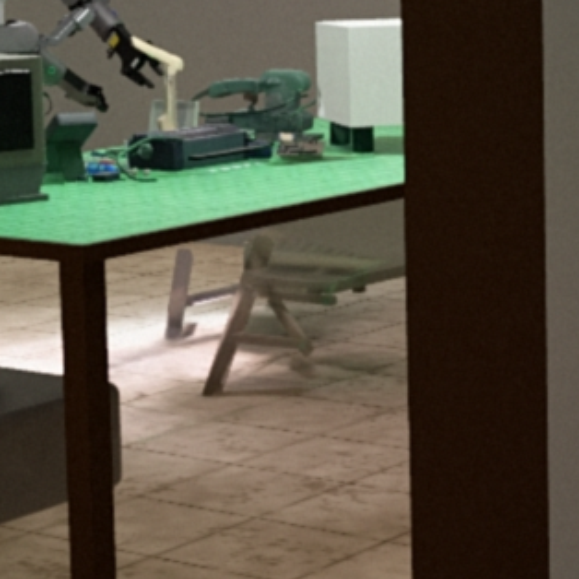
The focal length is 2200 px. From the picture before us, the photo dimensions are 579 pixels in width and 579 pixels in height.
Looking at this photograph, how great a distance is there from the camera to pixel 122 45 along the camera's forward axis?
453.0cm

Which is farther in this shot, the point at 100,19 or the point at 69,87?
the point at 100,19

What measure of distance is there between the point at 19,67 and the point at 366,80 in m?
0.83

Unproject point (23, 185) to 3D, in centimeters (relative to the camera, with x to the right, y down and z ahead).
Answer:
(-44.0, -17.2, 363.4)

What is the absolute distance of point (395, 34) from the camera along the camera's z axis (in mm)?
4179

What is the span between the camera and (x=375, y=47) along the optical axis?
4.17 m

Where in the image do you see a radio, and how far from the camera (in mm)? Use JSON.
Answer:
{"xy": [229, 142], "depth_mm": 4143}

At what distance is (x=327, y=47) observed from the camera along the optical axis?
432.0cm

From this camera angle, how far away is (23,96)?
11.797 feet

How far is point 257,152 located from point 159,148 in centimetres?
23.8

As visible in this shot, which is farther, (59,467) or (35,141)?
(59,467)

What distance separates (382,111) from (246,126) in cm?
43.4

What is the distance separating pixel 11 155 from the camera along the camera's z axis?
3.61 meters

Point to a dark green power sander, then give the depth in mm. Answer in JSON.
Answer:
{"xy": [294, 85], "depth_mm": 4501}

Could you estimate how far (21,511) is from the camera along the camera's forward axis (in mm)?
4219

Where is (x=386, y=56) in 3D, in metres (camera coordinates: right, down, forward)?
(0.185, -0.445, 4.182)

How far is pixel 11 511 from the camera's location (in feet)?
13.77

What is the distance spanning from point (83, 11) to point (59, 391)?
0.75 m

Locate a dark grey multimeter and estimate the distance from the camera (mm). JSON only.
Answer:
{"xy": [69, 153], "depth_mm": 3925}

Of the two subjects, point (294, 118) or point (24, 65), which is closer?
point (24, 65)
